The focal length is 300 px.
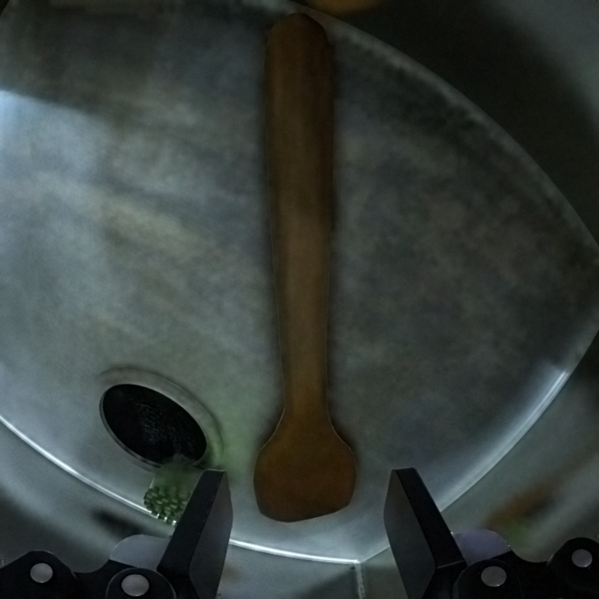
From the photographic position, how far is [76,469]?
0.646 ft

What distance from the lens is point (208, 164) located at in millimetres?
121

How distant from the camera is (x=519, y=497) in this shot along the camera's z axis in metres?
0.145

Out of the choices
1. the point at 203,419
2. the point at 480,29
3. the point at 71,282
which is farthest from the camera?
the point at 203,419

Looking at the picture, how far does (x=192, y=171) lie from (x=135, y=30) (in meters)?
0.094

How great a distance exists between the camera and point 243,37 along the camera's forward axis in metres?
0.098

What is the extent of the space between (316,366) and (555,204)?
169mm

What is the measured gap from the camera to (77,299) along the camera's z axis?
0.476ft

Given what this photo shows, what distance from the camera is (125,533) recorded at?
0.175 meters

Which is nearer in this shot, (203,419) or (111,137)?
(111,137)

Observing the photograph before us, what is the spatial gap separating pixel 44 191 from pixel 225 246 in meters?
0.122

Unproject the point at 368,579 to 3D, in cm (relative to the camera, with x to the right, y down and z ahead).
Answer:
(7.6, 30.9, 21.7)

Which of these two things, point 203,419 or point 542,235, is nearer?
point 542,235

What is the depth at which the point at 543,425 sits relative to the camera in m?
0.162

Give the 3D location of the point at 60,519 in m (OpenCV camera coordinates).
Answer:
(-0.210, 0.193, 0.146)

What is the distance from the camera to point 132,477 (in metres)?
0.197

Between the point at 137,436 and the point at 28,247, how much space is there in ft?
0.541
